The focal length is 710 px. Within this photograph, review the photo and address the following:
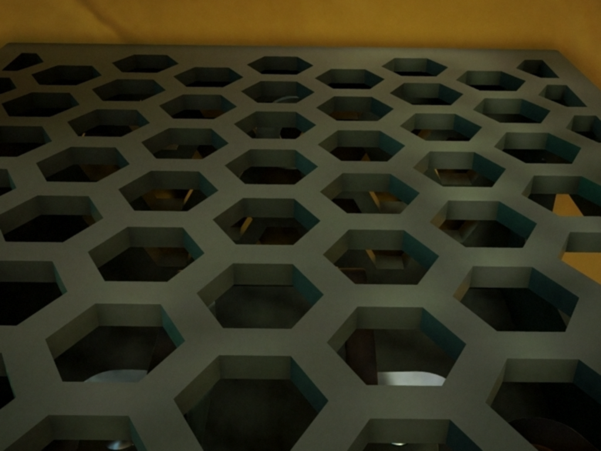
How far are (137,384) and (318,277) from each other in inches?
1.06

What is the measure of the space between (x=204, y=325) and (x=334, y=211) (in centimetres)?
3.1

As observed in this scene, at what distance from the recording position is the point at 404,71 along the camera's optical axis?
0.171 metres

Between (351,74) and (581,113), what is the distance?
5.0 centimetres

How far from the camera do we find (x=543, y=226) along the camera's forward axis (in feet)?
0.328

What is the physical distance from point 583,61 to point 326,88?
0.072 m

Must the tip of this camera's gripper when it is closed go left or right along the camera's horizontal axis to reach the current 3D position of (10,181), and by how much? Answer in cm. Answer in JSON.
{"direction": "left", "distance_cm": 4.0}

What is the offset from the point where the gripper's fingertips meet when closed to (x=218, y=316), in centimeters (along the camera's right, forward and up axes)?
(-1.6, 4.8, -0.7)

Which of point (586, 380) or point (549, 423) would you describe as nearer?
point (586, 380)

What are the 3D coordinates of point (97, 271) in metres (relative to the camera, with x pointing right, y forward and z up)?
(-0.025, 0.089, -0.006)

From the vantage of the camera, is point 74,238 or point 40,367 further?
point 74,238

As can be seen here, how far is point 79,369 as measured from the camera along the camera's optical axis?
17.2cm

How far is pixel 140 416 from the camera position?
0.068 meters

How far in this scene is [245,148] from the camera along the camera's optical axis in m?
0.122

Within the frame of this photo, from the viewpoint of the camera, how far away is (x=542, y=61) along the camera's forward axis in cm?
16.8

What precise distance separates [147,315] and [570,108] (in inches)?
3.81

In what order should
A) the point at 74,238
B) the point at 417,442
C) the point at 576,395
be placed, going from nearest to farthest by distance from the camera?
1. the point at 417,442
2. the point at 74,238
3. the point at 576,395

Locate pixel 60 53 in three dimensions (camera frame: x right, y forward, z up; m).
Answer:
(-0.056, 0.167, 0.040)

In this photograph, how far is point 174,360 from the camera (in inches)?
2.94

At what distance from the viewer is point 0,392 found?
0.159 metres

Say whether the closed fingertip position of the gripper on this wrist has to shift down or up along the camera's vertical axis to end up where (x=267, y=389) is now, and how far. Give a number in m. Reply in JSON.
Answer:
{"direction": "down", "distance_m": 0.021}

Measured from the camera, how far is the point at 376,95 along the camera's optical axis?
14.5cm

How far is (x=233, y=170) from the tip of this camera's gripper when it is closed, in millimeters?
36

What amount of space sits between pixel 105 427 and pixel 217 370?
13 mm

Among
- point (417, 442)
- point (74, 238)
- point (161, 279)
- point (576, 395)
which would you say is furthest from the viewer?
point (161, 279)

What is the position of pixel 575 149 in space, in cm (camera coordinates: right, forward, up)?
(4.8, 12.5, 1.3)

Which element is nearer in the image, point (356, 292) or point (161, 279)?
point (356, 292)
